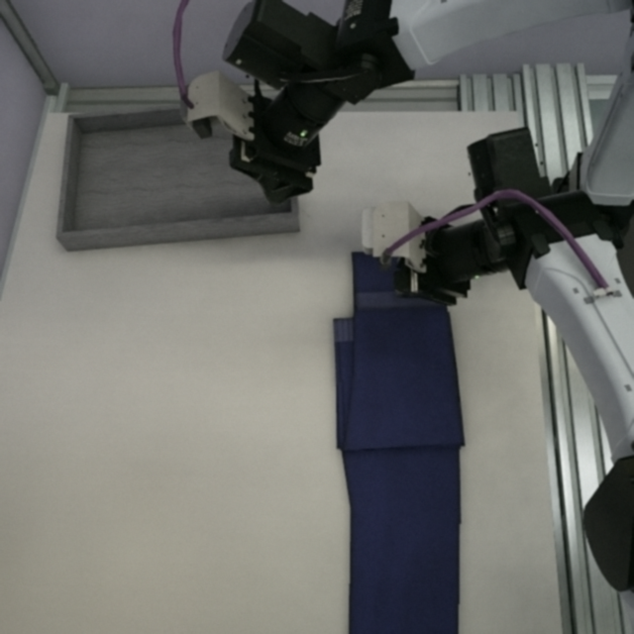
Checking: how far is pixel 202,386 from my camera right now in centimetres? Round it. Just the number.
83

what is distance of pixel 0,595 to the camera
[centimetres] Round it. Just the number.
75

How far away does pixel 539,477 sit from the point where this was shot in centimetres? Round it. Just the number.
76

